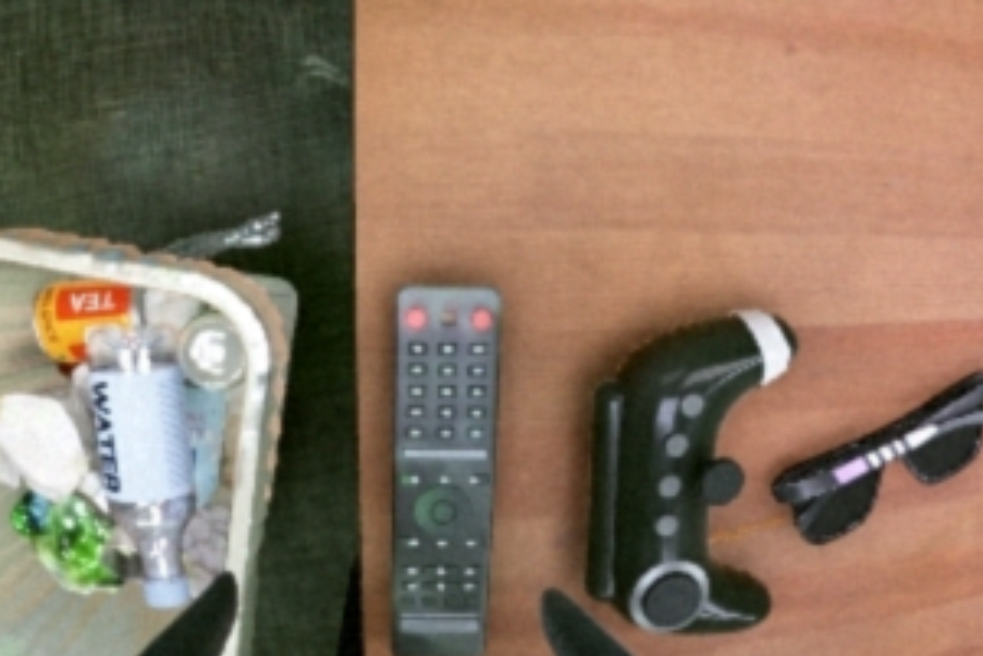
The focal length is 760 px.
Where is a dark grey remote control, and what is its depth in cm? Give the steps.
Location: (458, 549)
Edges: (392, 471), (496, 474)
Size in pixels = sqrt((496 - 392)**2 + (474 - 471)**2) = 104 px
Actual size ~ 4.4 cm
Distance = focal length * actual size / size in pixels = 760 * 4.4 / 104 = 32.2 cm
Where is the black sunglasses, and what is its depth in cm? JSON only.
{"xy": [847, 491], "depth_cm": 32.7}
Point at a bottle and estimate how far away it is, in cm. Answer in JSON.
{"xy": [148, 442], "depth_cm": 46.0}
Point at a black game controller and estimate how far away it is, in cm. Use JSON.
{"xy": [635, 478], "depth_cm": 30.2}
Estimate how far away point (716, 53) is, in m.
0.322
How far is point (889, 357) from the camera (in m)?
0.328
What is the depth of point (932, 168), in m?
0.324
